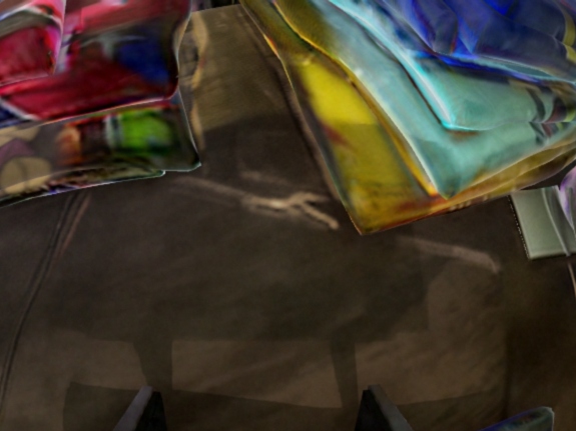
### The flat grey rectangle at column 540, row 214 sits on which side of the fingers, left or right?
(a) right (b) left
(a) right

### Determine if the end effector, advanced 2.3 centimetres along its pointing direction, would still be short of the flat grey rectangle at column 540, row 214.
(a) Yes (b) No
(a) Yes

